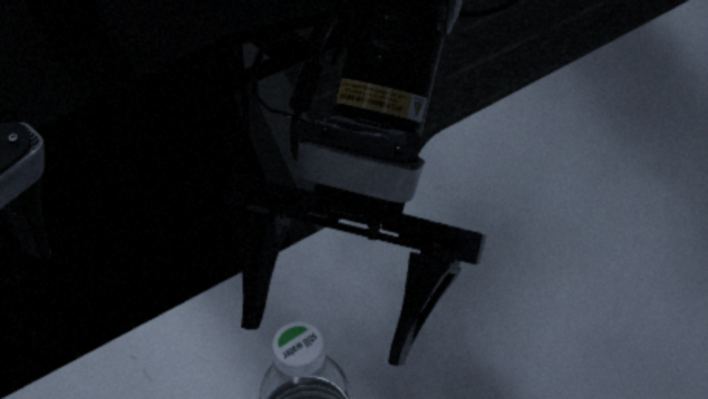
width of the white bottle cap near (292, 353): 3 cm.
the white bottle cap near (292, 353) observed depth: 142 cm.
